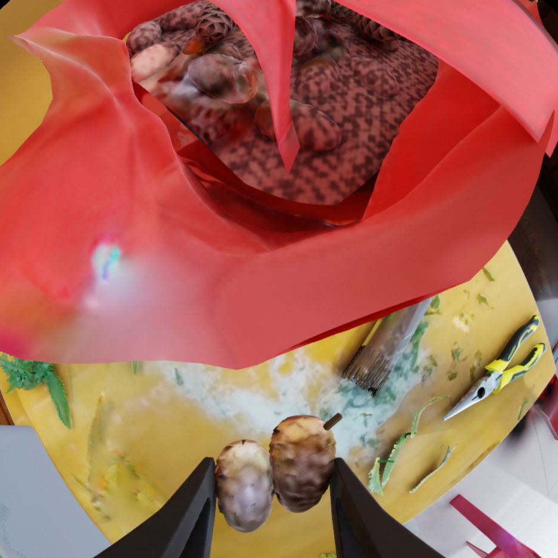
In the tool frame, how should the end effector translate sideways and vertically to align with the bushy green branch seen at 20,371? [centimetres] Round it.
left by 23 cm / down by 3 cm
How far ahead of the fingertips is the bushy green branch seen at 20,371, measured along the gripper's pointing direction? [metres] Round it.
0.07 m
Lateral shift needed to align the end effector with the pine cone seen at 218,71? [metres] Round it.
left by 0.02 m
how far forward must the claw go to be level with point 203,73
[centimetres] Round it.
4 cm
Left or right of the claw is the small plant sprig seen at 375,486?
right
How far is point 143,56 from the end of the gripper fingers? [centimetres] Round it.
22 cm
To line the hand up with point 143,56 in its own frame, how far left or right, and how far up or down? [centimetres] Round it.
left by 8 cm / up by 19 cm
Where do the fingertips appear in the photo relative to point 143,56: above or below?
below
